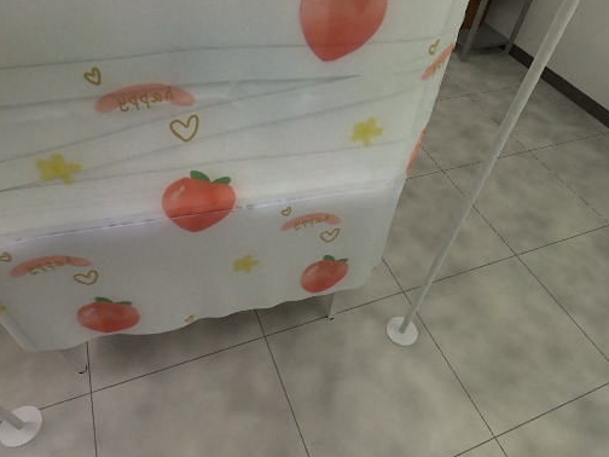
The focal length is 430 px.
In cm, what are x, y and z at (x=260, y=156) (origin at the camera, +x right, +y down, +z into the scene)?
(-9.4, -15.4, 92.5)

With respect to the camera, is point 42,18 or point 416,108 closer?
point 42,18

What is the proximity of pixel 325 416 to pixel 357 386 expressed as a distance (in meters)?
0.154

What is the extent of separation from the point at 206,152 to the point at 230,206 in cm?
16.2

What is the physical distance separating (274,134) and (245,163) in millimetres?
92

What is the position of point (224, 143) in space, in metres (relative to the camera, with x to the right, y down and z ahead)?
(-0.163, -0.173, 0.879)

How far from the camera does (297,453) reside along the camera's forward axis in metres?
1.356

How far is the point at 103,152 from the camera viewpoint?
80.8 cm

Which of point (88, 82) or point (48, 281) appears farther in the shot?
point (48, 281)

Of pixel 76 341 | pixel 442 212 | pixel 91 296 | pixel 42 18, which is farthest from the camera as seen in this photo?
pixel 442 212

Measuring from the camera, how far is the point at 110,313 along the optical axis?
1.187 metres

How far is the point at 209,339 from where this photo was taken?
5.200 feet

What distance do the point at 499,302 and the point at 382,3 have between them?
1.427 meters

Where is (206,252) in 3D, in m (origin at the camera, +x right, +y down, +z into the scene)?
(-0.249, 0.060, 1.097)

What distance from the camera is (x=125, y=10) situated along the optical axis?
2.101ft

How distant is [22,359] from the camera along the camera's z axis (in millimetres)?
1483

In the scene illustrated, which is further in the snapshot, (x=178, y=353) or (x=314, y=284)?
(x=178, y=353)

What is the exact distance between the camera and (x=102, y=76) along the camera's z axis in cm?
70.0

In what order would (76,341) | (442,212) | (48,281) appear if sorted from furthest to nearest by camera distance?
(442,212) → (76,341) → (48,281)

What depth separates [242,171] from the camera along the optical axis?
3.093 feet

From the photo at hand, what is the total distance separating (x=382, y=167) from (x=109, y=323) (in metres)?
0.866

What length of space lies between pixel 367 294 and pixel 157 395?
0.863 metres

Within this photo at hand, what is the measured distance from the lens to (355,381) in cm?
152.3
